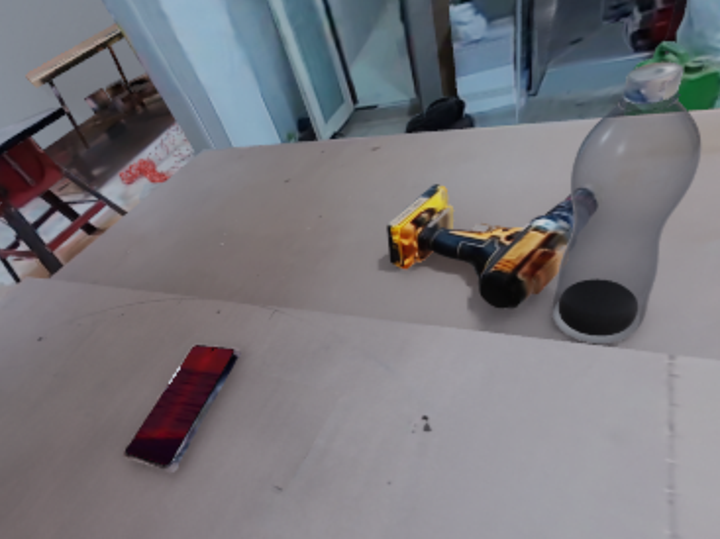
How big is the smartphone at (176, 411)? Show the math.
True size ≈ 16.8 cm
Endpoints: (147, 464), (214, 345)
Apparent size = sqrt((214 - 147)^2 + (464 - 345)^2) = 137 px
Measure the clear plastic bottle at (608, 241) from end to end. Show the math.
True size ≈ 21.5 cm
Endpoints: (574, 337), (658, 102)
Apparent size = sqrt((658 - 574)^2 + (337 - 102)^2) = 250 px
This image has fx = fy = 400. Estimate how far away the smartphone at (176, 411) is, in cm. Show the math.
Depth = focal length * true size / apparent size = 400 * 16.8 / 137 = 49.1 cm
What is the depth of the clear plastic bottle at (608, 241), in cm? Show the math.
Depth = focal length * true size / apparent size = 400 * 21.5 / 250 = 34.4 cm
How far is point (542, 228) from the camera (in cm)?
46.7
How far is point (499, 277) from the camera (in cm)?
44.5
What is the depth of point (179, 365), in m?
0.548
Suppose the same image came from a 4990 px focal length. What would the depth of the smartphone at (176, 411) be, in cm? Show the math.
Depth = focal length * true size / apparent size = 4990 * 16.8 / 137 = 611.9 cm
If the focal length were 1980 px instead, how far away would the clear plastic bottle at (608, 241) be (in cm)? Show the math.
Depth = focal length * true size / apparent size = 1980 * 21.5 / 250 = 170.3 cm
